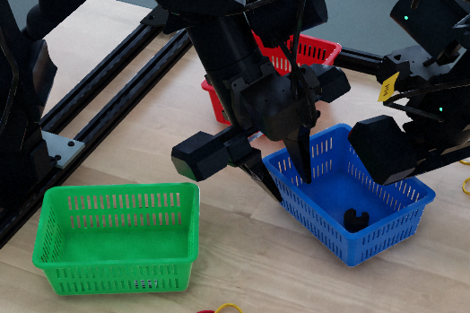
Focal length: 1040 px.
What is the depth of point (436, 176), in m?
1.157
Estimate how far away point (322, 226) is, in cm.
104.4
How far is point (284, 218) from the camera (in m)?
1.103
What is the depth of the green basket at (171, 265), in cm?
99.6
